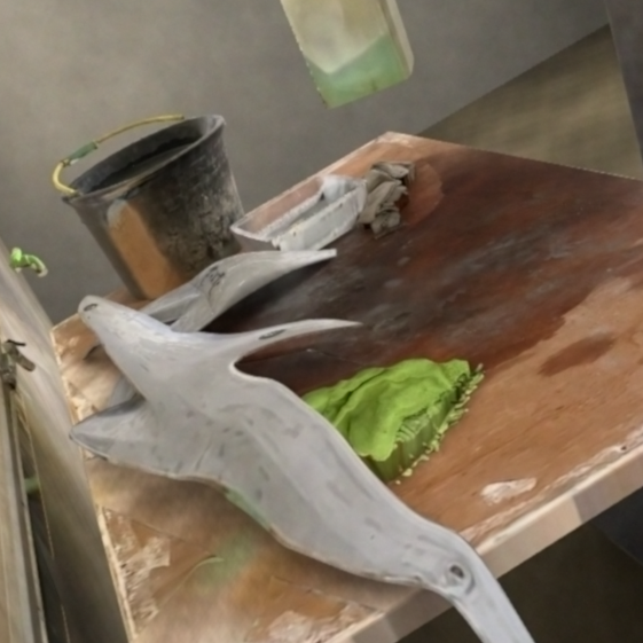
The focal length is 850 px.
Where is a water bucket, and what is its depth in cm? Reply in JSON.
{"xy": [159, 201], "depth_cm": 124.2}
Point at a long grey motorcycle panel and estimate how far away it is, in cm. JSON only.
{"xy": [229, 445], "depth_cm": 76.7}
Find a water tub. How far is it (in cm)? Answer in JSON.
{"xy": [321, 202], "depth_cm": 133.6}
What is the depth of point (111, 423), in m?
0.950
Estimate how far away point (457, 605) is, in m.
0.560
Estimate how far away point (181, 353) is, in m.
1.004
